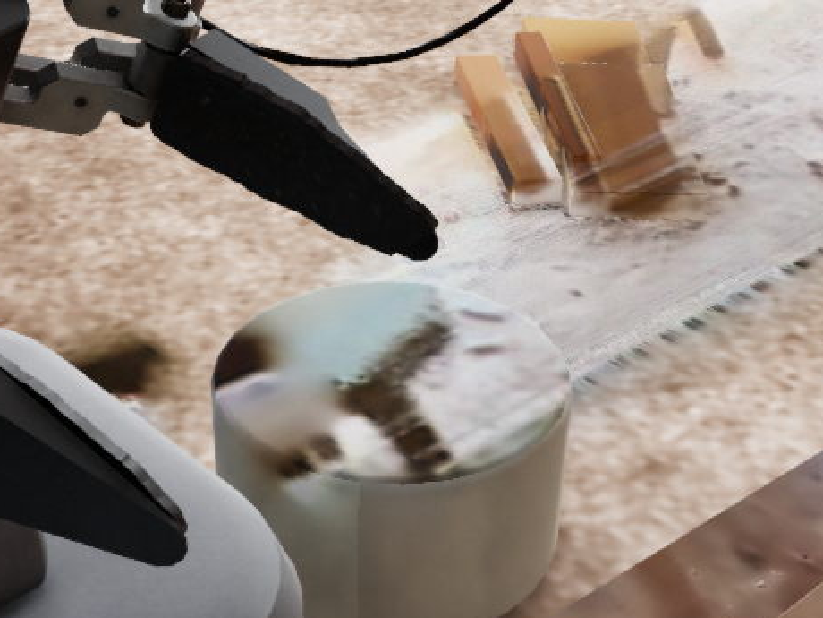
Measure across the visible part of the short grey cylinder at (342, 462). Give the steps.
True size ≈ 33.0 cm
Endpoints: (215, 462), (565, 462)
Size in pixels = 565 - 215 = 350 px
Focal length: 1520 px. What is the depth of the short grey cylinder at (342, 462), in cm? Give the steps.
Depth = focal length · true size / size in pixels = 1520 · 33.0 / 350 = 143.3 cm
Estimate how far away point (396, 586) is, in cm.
139.1
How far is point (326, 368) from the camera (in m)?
1.467
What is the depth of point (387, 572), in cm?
138.2
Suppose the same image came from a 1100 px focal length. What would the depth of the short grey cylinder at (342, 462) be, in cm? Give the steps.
Depth = focal length · true size / size in pixels = 1100 · 33.0 / 350 = 103.7 cm
